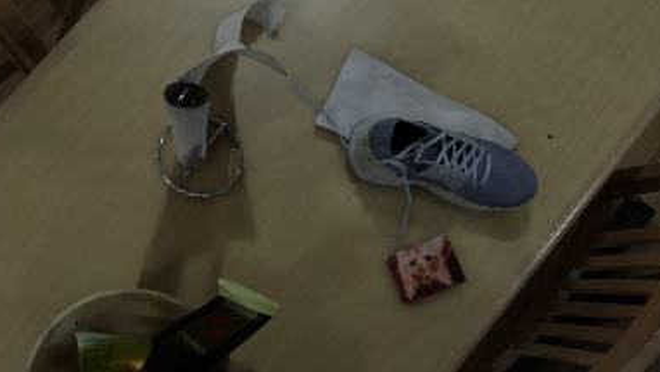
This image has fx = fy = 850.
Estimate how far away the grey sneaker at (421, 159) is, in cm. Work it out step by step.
Physical size ≈ 27.0 cm
Endpoints: (349, 140), (537, 190)
Size in pixels = √((537 - 349)² + (190 - 140)²) = 195 px
Distance = focal length × physical size / size in pixels = 850 × 27.0 / 195 = 117.7 cm
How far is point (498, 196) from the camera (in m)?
1.184
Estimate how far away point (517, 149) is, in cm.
126.0
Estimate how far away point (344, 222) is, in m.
1.232
